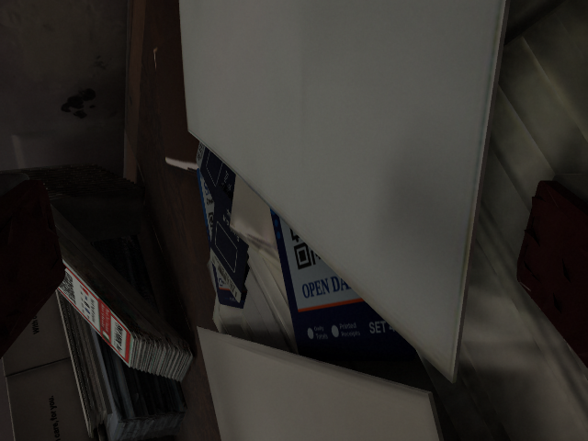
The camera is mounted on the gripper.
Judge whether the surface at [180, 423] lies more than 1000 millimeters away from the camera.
no
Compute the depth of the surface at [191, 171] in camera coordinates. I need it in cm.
The depth is 33.8 centimeters.
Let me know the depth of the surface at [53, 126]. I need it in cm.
Its depth is about 50.3 centimeters.
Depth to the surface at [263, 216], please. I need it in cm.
Somewhere near 20.6 centimeters.
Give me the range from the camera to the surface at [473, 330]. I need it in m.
Close to 0.095 meters.
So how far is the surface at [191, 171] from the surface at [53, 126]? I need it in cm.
Straight line: 25.4 centimeters.
